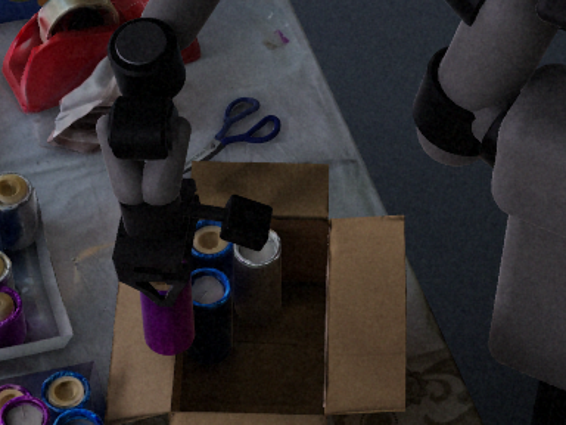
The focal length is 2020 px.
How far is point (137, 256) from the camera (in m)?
1.86
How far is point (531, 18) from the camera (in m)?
1.81
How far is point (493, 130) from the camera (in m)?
1.89
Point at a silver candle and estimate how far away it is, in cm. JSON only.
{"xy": [11, 189], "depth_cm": 223.9}
